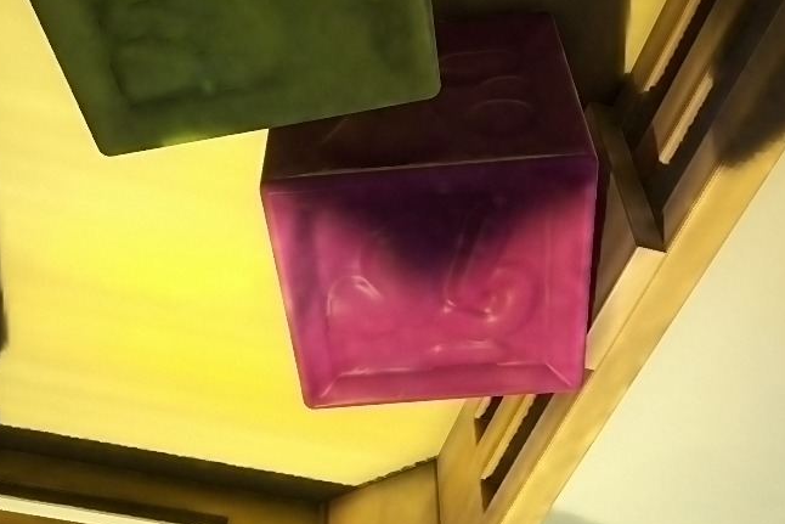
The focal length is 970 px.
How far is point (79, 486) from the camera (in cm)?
27.5
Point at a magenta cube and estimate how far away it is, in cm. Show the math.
Pixel: (425, 294)
Endpoints: (267, 225), (596, 198)
Span in the image = sqrt((596 - 267)^2 + (225 - 198)^2) = 330 px
Actual span ≈ 5.3 cm
Depth = focal length * actual span / span in the image = 970 * 5.3 / 330 = 15.6 cm
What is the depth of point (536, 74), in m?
0.175
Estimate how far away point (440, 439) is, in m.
0.275
